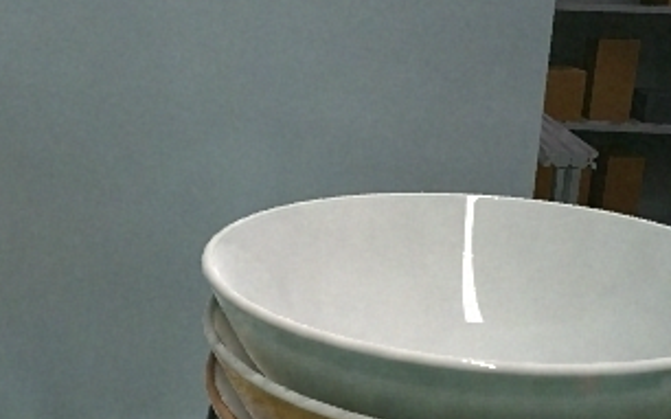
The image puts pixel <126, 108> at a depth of 40 centimeters.
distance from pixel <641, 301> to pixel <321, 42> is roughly 18 centimeters
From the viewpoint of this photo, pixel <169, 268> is 41 centimeters away.
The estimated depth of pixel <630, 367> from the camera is 17 centimeters.
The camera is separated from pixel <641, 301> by 28 centimeters.
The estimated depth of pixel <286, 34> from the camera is 39 centimeters.
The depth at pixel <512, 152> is 39 centimeters.
